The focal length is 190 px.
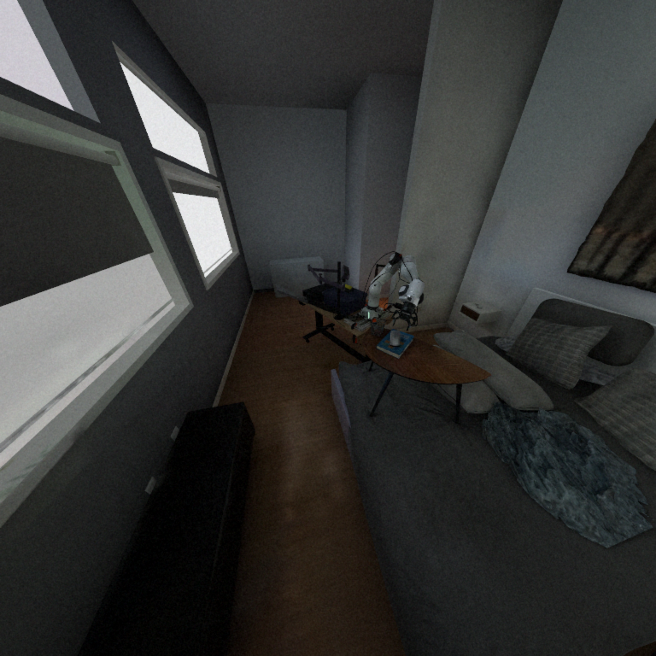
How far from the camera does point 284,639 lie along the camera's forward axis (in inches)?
37.04

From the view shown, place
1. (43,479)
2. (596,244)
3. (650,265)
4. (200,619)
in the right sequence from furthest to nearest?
(596,244), (650,265), (200,619), (43,479)

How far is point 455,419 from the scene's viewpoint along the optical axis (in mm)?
1352

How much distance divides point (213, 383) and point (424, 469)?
6.789 feet

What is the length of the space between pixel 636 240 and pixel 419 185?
169.6cm

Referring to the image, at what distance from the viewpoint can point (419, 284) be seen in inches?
48.09

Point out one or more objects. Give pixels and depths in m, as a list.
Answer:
- patterned pillow (548, 346): 1.520 m
- blue gray blanket (590, 496): 0.940 m

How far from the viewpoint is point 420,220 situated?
2274 mm

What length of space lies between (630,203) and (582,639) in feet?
8.216

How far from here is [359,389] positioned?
63.39 inches

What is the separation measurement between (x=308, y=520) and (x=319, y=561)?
7.72 inches

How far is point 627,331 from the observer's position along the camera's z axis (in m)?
1.338

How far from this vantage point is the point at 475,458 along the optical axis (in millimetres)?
1129

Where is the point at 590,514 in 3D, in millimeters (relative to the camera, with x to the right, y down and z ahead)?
(1217, 865, 879)

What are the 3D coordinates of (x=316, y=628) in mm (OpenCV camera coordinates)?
(-59, 1524, 963)

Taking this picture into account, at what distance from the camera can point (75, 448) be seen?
79.4cm

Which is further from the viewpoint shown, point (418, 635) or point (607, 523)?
point (607, 523)

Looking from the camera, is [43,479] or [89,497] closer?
[43,479]
